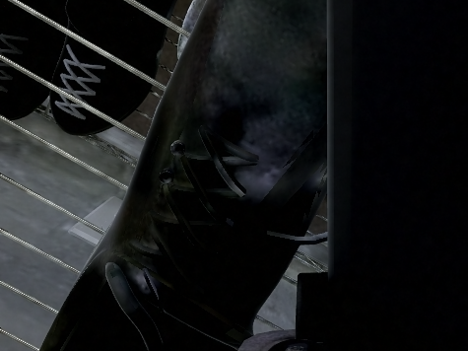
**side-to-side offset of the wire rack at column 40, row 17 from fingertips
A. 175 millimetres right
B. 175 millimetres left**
B

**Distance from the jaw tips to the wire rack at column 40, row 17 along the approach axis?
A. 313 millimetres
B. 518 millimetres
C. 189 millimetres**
C

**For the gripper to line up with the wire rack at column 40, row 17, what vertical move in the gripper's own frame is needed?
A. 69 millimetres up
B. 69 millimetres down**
A

